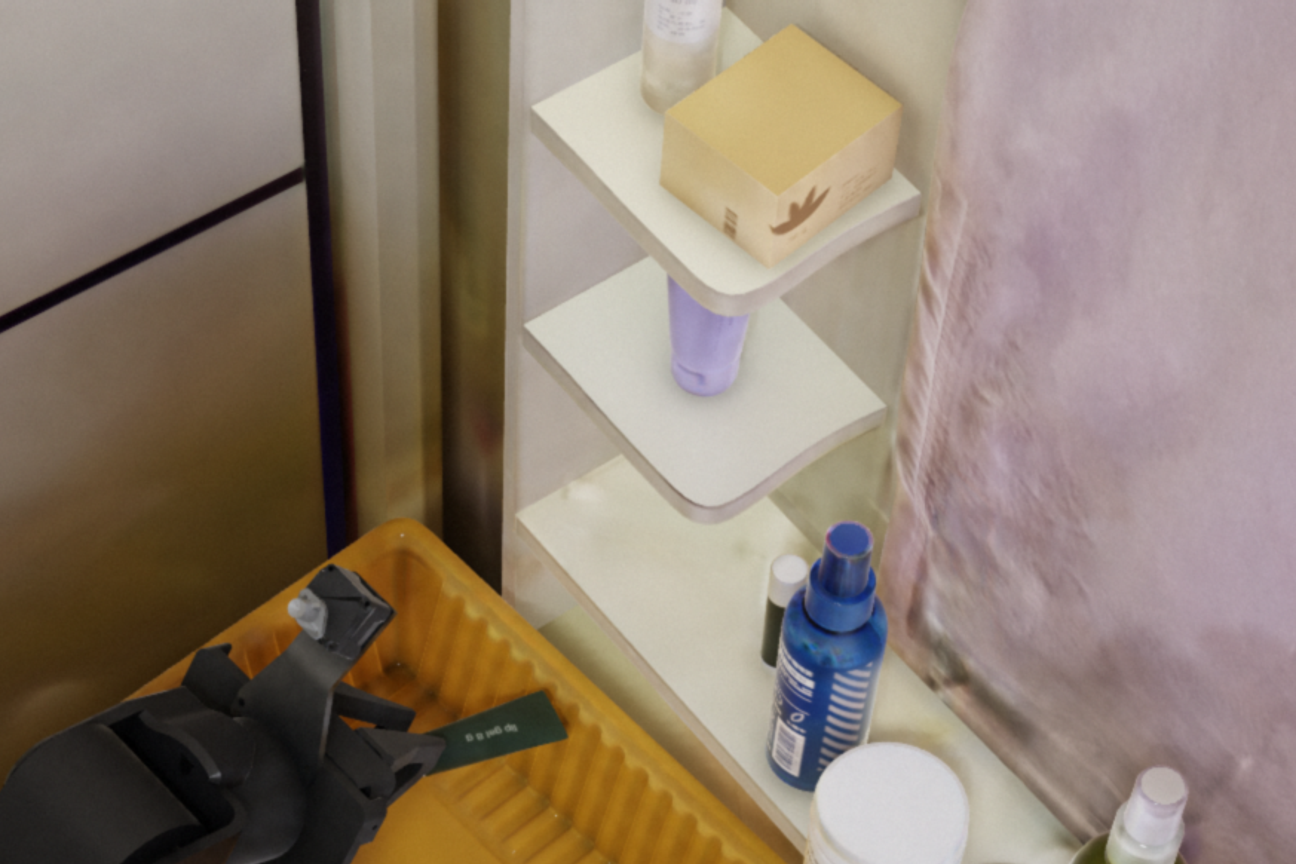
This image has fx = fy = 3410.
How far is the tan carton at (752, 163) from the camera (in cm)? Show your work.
Physical size ≈ 7.9 cm
Opposite edges: (691, 210), (866, 78)
Apparent size = √((866 - 691)² + (210 - 78)²) = 219 px
Distance from the camera = focal length · physical size / apparent size = 3410 · 7.9 / 219 = 123.0 cm
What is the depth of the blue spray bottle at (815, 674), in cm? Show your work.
Physical size ≈ 4.0 cm
Opposite edges: (776, 668), (877, 685)
Apparent size = √((877 - 776)² + (685 - 668)²) = 102 px
Distance from the camera = focal length · physical size / apparent size = 3410 · 4.0 / 102 = 133.7 cm
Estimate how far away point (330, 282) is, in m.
1.653
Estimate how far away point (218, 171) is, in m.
1.535
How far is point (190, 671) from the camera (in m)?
1.334
